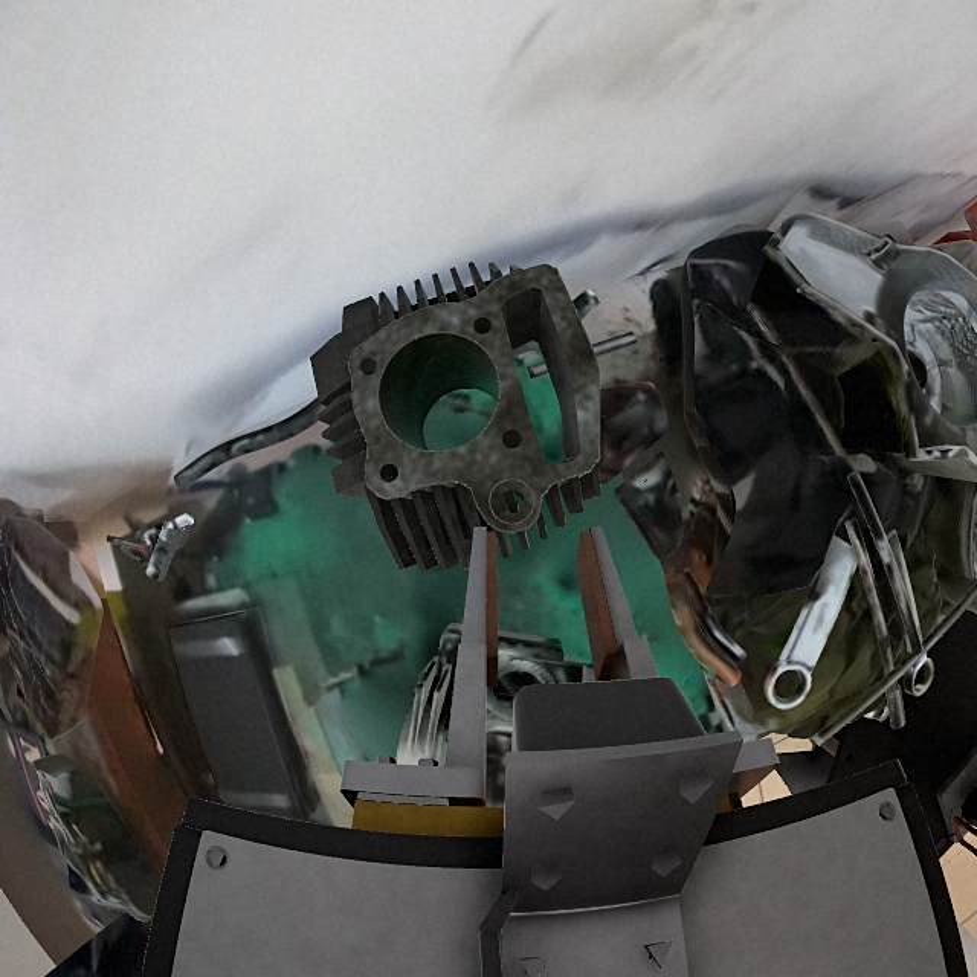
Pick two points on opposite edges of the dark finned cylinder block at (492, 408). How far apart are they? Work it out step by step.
Physical size ≈ 13.2 cm
Endpoints: (325, 452), (599, 381)
Apparent size = √((599 - 325)² + (452 - 381)²) = 283 px
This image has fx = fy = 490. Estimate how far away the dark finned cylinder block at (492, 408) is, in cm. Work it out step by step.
Depth = focal length × physical size / apparent size = 490 × 13.2 / 283 = 22.9 cm
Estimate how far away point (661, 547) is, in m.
0.28
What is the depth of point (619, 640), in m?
0.11
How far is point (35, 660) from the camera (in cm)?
19.3
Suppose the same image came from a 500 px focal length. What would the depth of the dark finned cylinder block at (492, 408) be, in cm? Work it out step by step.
Depth = focal length × physical size / apparent size = 500 × 13.2 / 283 = 23.3 cm
